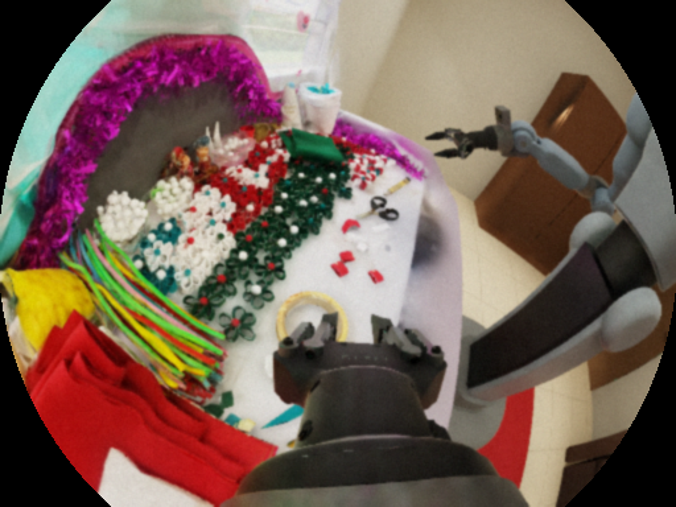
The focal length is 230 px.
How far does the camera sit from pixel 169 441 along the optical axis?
0.134 metres

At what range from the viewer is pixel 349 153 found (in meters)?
0.596

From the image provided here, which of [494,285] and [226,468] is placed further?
[494,285]

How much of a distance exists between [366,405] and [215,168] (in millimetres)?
487

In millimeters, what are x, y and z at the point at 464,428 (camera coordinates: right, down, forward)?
(408, 566, 530)

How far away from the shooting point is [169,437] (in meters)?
0.136

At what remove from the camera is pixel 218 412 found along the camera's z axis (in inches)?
7.74

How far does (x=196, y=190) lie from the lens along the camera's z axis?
0.359 m

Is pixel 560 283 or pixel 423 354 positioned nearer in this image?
pixel 423 354

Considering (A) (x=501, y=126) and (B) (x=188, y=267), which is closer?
(B) (x=188, y=267)

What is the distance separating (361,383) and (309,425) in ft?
0.076

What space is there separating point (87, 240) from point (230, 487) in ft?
1.124

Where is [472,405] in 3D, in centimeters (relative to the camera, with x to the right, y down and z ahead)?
(42.1, 47.9, 54.2)

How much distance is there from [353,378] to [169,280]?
11.65 inches

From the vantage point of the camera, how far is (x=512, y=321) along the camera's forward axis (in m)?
0.482

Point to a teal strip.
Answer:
[291,415]

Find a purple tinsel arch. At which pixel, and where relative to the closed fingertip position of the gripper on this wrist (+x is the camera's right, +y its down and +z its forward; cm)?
(188, 61), offset (-24.2, -35.0, -1.1)

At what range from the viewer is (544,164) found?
0.430 metres

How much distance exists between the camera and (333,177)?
19.64 inches
